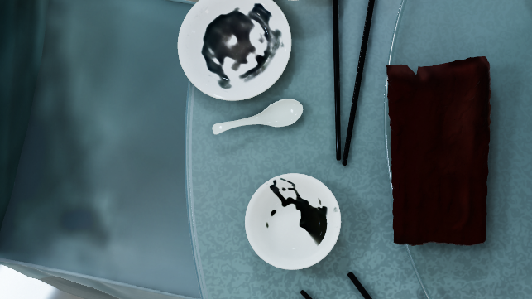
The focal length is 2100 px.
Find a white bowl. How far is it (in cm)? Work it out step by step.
Location: (289, 234)
Opposite edges: (292, 173), (292, 269)
Size in the image = 269 - 173 = 96 px
Real size ≈ 11.7 cm
Distance = focal length · real size / size in the image = 2100 · 11.7 / 96 = 255.9 cm
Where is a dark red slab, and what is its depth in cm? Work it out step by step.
Location: (440, 145)
Opposite edges: (438, 64), (444, 242)
Size in the image = √((444 - 438)² + (242 - 64)²) = 178 px
Real size ≈ 21.5 cm
Distance = focal length · real size / size in the image = 2100 · 21.5 / 178 = 253.7 cm
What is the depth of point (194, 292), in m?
2.925
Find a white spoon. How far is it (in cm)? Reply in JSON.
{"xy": [287, 108], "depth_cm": 260.5}
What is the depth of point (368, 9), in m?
2.601
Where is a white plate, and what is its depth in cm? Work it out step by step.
Location: (256, 50)
Opposite edges: (177, 50), (291, 50)
Size in the image = 291 - 177 = 114 px
Real size ≈ 14.2 cm
Distance = focal length · real size / size in the image = 2100 · 14.2 / 114 = 261.6 cm
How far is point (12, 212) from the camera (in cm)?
297.2
